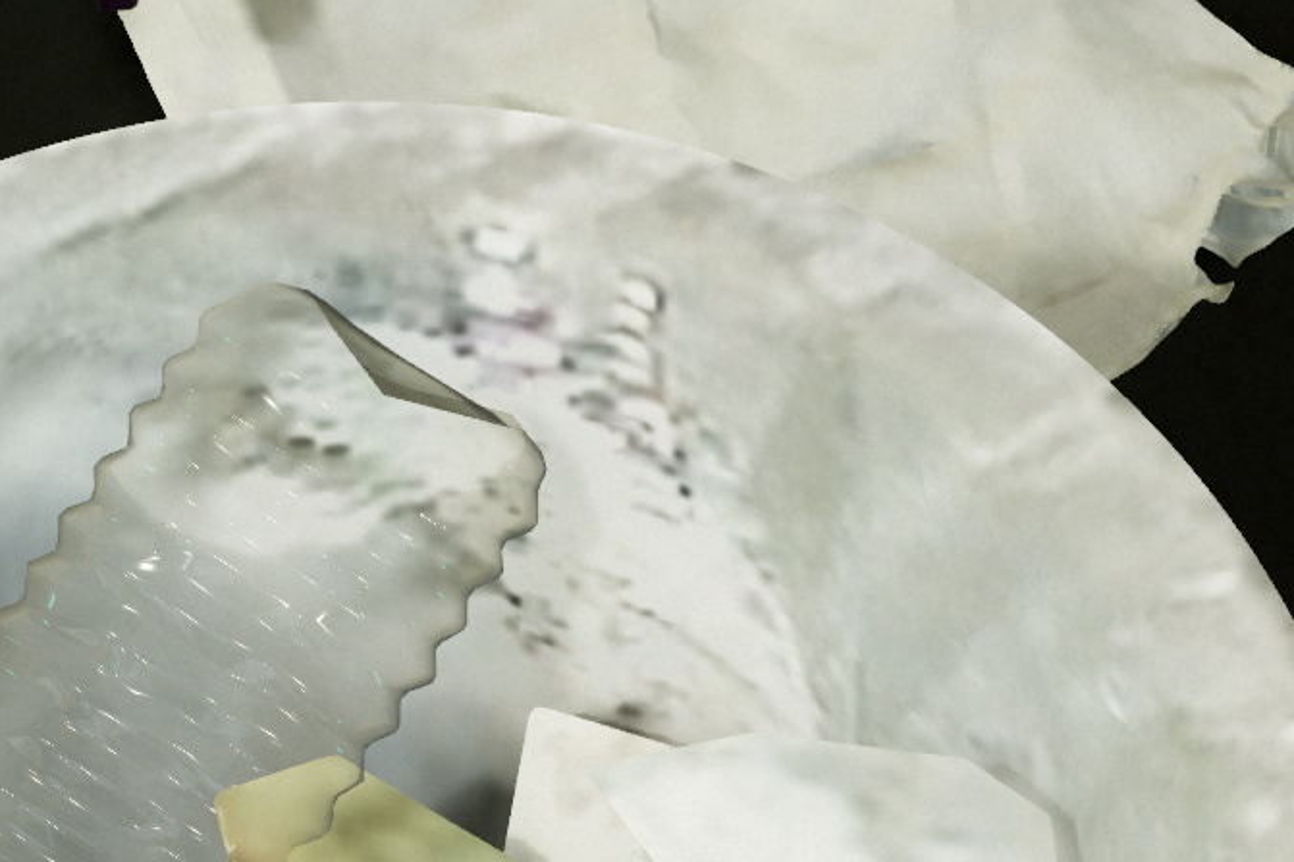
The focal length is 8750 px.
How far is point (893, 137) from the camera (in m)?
1.570
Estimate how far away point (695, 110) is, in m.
1.570
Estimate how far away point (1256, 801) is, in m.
1.189
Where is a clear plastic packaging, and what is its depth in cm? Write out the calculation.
Position in the image: (276, 602)
Endpoints: (46, 554), (364, 770)
Size in pixels = √((364 - 46)² + (770 - 554)²) = 384 px
True size ≈ 5.5 cm
Distance from the camera = focal length × true size / size in pixels = 8750 × 5.5 / 384 = 125.3 cm
